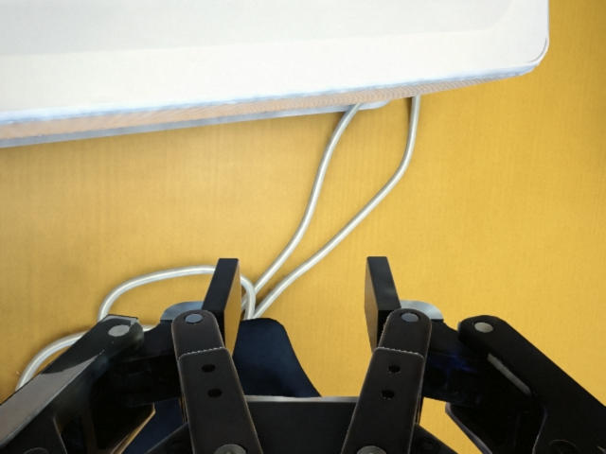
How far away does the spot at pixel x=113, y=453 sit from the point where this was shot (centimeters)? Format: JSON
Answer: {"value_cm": 14.7}
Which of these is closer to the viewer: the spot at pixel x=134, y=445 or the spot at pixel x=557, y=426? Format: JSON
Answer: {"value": "spot at pixel x=557, y=426"}
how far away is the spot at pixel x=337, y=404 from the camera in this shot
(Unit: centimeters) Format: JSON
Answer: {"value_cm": 12.6}
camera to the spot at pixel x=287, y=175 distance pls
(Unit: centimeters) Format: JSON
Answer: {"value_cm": 41.4}
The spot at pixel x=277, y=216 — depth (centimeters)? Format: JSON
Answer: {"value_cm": 41.6}
